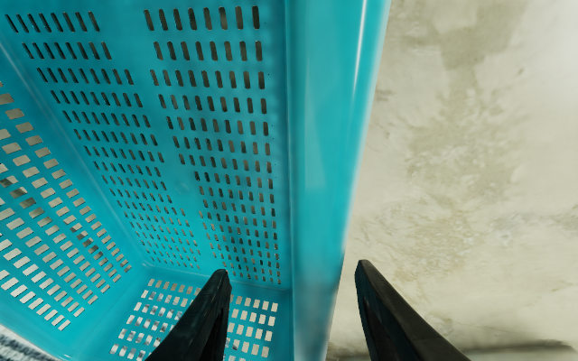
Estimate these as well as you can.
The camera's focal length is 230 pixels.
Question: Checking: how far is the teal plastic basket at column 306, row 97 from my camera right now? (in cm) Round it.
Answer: 3 cm

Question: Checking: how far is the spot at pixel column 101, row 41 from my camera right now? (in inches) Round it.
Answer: 6 in

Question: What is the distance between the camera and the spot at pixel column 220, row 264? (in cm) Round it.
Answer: 26 cm

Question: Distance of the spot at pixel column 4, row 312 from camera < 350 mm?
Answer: yes

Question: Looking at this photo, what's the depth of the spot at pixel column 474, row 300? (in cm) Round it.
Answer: 22 cm

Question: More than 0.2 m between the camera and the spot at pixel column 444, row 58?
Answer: no

